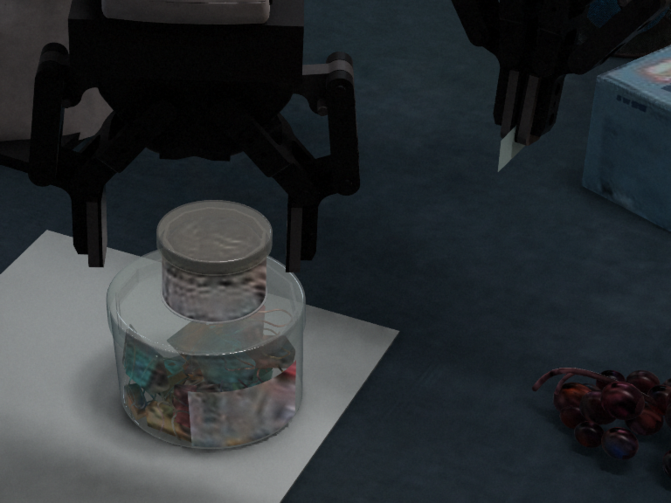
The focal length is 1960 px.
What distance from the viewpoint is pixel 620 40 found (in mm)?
947

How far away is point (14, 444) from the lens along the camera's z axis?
3.308 feet

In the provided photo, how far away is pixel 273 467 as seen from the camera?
1.001 meters

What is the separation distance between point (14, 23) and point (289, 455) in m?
0.366

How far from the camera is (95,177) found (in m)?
0.866

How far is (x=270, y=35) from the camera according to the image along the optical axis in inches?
29.67

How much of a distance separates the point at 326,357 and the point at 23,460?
181 millimetres

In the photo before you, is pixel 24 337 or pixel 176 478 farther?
pixel 24 337

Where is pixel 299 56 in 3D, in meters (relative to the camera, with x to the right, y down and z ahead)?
(-0.014, -0.075, 0.759)

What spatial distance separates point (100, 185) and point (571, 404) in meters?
0.303

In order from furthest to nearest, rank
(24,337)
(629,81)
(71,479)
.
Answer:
(629,81) > (24,337) > (71,479)

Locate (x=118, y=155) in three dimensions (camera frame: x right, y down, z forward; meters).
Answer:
(-0.094, -0.042, 0.854)

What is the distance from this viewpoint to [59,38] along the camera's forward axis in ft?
4.045

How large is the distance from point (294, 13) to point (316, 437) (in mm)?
324

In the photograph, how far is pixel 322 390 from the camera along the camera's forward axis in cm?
105.6

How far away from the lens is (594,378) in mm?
1026

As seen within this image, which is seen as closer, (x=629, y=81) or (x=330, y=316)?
(x=330, y=316)

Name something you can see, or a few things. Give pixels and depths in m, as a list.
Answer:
- clear plastic jar (251,399): 0.997 m
